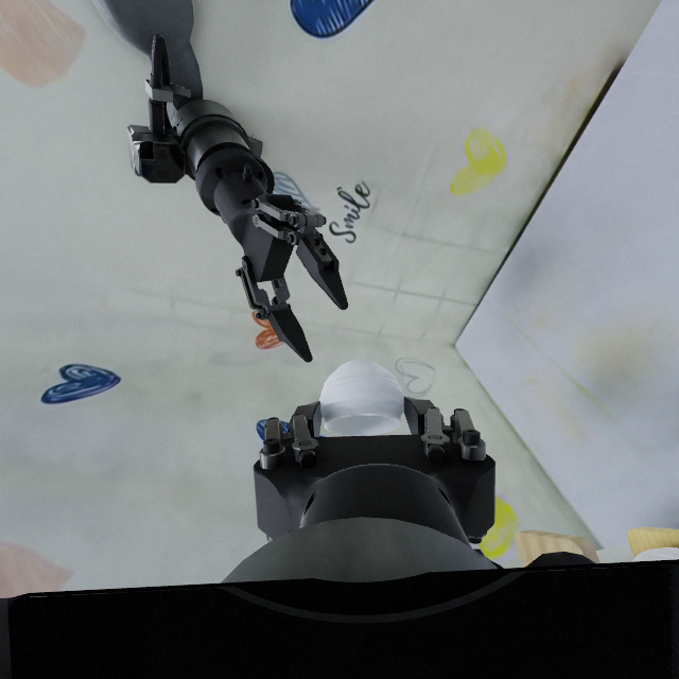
Q: Roughly how far is pixel (315, 219) from pixel (540, 308) in the actual scene?
(A) 768 millimeters
(B) 356 millimeters
(C) 3565 millimeters
(D) 1654 millimeters
A: (B) 356 millimeters
Q: Roughly how far is pixel (667, 257) from pixel (431, 469) in the actual scene?
(A) 76 millimeters
(B) 167 millimeters
(C) 366 millimeters
(D) 803 millimeters
A: (C) 366 millimeters
Q: Roughly how far is pixel (665, 223) from pixel (672, 395) in the actual scene?
(A) 32 millimeters
(B) 96 millimeters
(C) 56 millimeters
(D) 167 millimeters
A: (D) 167 millimeters
Q: Depth-wise, which is further back, pixel (315, 219) or pixel (667, 257)?
(A) pixel (315, 219)
(B) pixel (667, 257)
A: (B) pixel (667, 257)
Q: In this image, which is closer: pixel (672, 274) or pixel (540, 308)?
(A) pixel (540, 308)
(B) pixel (672, 274)
A: (B) pixel (672, 274)
Q: How much more remote from the camera is pixel (665, 223) than pixel (431, 469)?
(A) 193 millimeters
(B) 346 millimeters
A: (A) 193 millimeters
Q: Does pixel (672, 395) fall at a range of less than 130 millimeters from the camera?
(A) Yes
(B) No
A: (B) No
